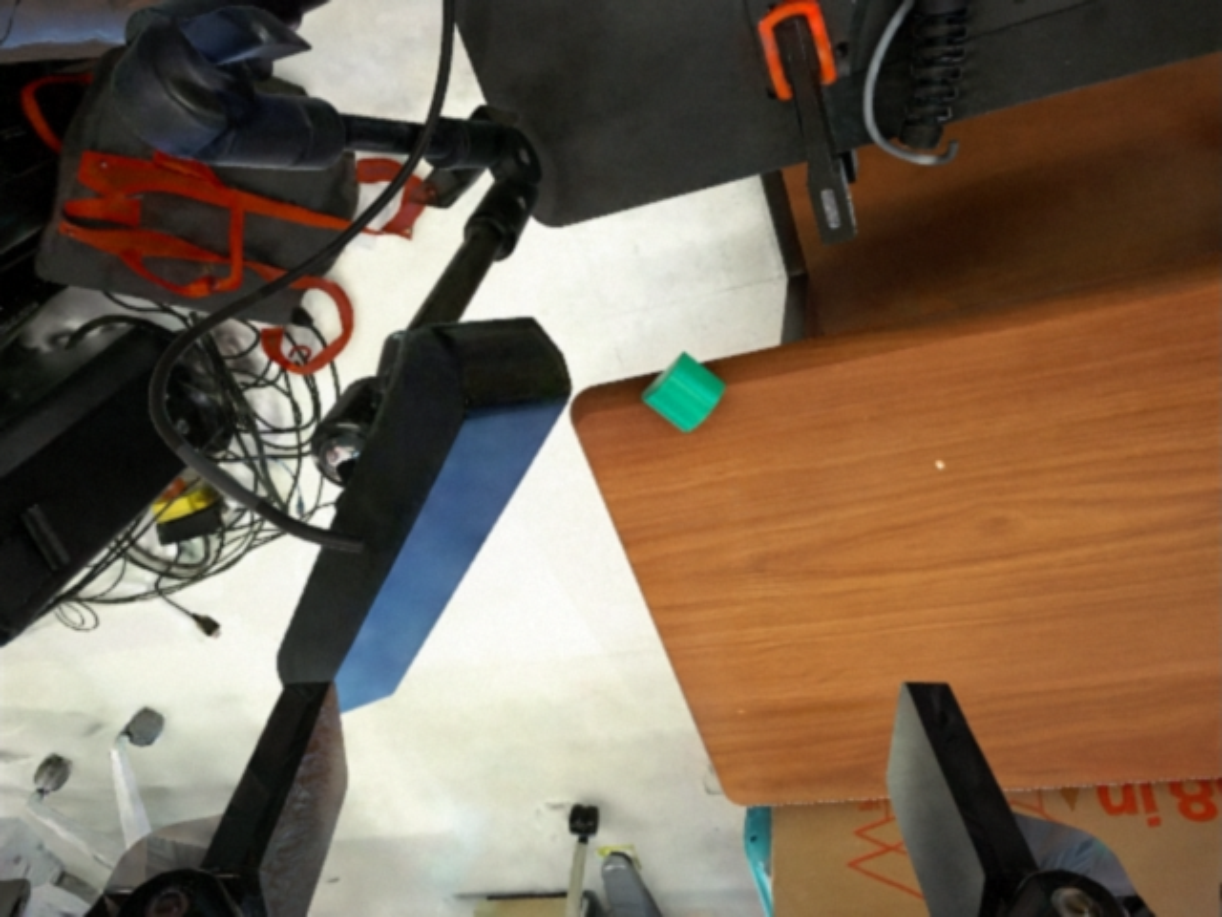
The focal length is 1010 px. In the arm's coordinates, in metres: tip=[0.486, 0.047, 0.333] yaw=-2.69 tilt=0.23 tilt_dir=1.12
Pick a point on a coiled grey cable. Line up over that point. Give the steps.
Coiled grey cable: at (907, 4)
Going straight down, the gripper lands at: (762, 88)
Gap right in the image ≈ 0.060 m
Gap up in the image ≈ 0.044 m
Image right, in the arm's axes = (cos(yaw), sin(yaw)) = (cos(-2.69), sin(-2.69)) = (-0.900, -0.436)
Image up, in the arm's axes = (-sin(yaw), cos(yaw)) = (0.436, -0.900)
Move = gap right × image right + gap up × image up = 0.060 × (-0.900, -0.436) + 0.044 × (0.436, -0.900) = (-0.035, -0.066) m
Goal = tip + move = (0.486, 0.047) + (-0.035, -0.066) = (0.451, -0.019) m
Distance to move = √((-0.035)² + (-0.066)²) = 0.075 m
Lined up before the move (within 0.02 m)? 0.075 ≥ 0.02, so no
